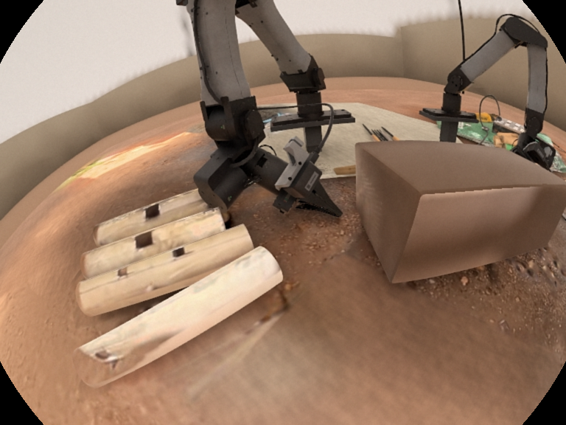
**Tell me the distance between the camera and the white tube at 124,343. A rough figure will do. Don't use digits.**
fourteen centimetres

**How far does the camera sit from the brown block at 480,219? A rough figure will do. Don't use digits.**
seventeen centimetres

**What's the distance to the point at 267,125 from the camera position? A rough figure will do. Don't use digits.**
seventy-three centimetres

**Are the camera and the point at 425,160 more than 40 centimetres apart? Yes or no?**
no

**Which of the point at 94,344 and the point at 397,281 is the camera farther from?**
the point at 397,281

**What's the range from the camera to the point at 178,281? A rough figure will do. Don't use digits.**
twenty-three centimetres

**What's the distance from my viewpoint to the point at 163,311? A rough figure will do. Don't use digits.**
seventeen centimetres

